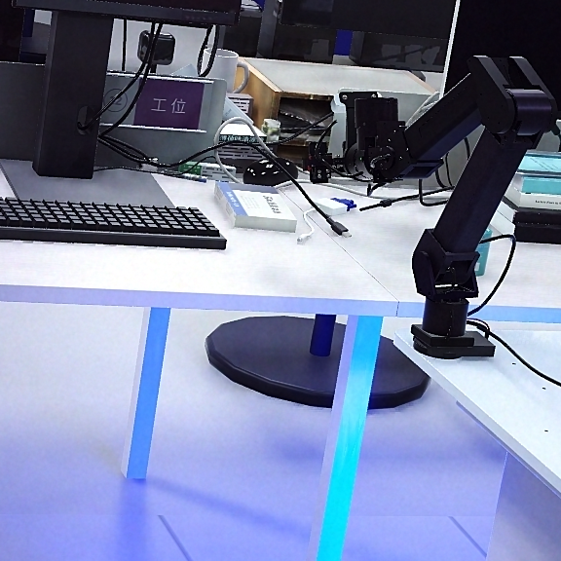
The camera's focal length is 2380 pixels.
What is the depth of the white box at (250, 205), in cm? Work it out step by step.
Real size ≈ 11.7 cm
Edges: (220, 203), (291, 210)
Size in the image = √((291 - 220)² + (210 - 203)²) = 71 px
Distance = focal length · real size / size in the image = 2380 · 11.7 / 71 = 392.2 cm
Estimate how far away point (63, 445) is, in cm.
471.5
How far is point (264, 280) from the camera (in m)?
3.444
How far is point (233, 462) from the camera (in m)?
4.780
